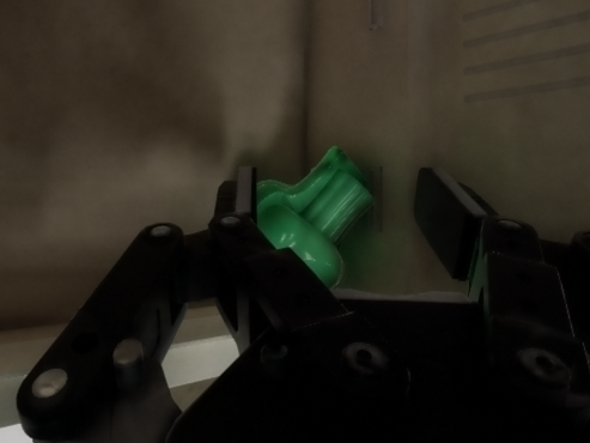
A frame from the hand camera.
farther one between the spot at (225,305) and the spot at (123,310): The spot at (225,305)
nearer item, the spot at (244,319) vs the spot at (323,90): The spot at (244,319)
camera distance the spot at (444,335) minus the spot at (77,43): -42 mm
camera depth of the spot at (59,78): 131 mm
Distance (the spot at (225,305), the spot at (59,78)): 94 mm
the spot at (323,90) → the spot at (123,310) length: 163 mm
